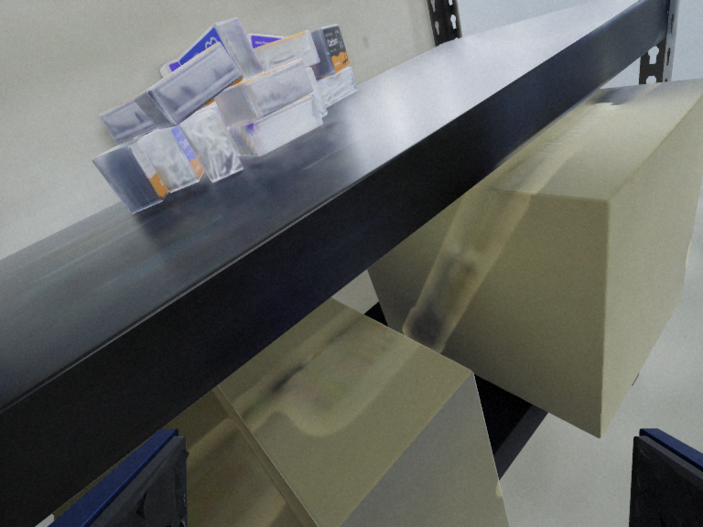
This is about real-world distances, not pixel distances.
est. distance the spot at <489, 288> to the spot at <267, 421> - 0.279m
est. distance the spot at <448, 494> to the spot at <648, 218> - 0.300m
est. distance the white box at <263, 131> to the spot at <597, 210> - 0.304m
